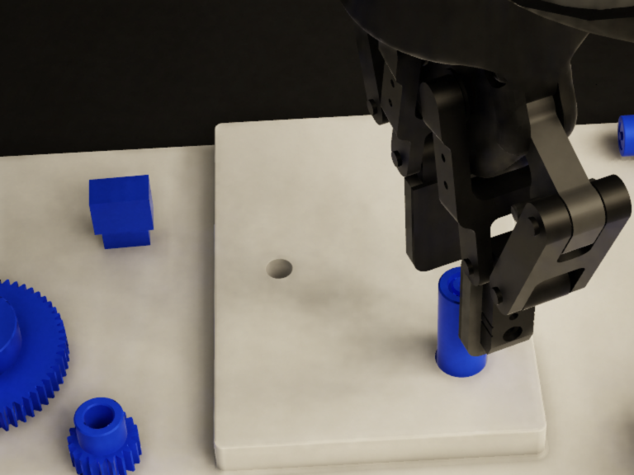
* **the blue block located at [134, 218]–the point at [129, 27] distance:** 13.6 centimetres
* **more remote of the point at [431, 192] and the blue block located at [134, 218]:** the blue block located at [134, 218]
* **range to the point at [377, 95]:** 53.5 centimetres
